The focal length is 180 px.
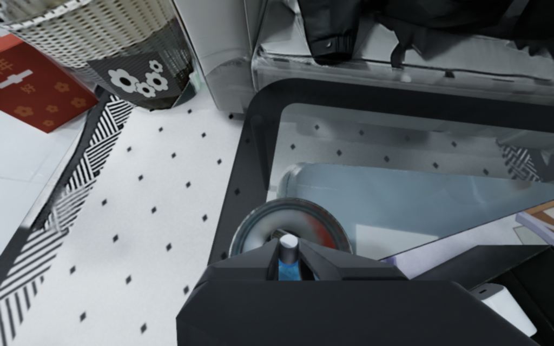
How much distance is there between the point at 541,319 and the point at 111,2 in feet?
3.32

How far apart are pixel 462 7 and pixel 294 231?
26.96 inches

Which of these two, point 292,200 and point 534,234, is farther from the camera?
point 534,234

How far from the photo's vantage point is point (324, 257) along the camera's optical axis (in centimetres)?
6.5

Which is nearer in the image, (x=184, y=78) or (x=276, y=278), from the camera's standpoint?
(x=276, y=278)

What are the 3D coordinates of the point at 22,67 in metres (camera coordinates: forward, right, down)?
(0.659, -0.908, -0.375)

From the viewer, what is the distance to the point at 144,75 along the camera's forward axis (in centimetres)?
68.6

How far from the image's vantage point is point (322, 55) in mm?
488

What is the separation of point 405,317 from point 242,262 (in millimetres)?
43

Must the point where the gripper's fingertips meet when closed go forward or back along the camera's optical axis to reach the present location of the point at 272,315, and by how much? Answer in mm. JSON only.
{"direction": "back", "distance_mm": 86}

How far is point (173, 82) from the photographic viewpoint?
77.2 cm

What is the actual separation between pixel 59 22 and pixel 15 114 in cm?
52.6

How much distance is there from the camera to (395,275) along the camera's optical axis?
0.161 feet

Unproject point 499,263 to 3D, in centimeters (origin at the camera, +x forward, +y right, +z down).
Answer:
(18.8, 22.6, 9.1)

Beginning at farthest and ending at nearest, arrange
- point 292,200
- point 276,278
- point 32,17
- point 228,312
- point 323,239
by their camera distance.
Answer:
point 32,17 > point 323,239 > point 292,200 > point 276,278 > point 228,312

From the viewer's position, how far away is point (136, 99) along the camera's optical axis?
2.527ft

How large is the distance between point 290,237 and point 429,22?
2.398ft

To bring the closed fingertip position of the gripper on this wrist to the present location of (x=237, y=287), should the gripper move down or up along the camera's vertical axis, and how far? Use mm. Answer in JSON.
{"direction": "up", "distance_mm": 22}

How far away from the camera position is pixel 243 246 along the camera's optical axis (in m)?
0.14

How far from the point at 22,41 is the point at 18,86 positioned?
16.4 cm

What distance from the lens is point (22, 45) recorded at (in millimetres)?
630

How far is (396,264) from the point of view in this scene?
0.24 metres

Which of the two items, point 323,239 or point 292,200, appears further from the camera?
point 323,239

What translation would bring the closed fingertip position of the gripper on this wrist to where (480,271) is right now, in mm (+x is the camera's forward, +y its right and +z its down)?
(62, 199, 49)

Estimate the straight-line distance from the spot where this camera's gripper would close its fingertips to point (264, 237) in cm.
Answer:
10.6

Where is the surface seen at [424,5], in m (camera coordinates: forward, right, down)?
(0.485, 0.387, -0.441)

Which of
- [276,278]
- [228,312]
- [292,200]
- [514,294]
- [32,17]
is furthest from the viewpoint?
[32,17]
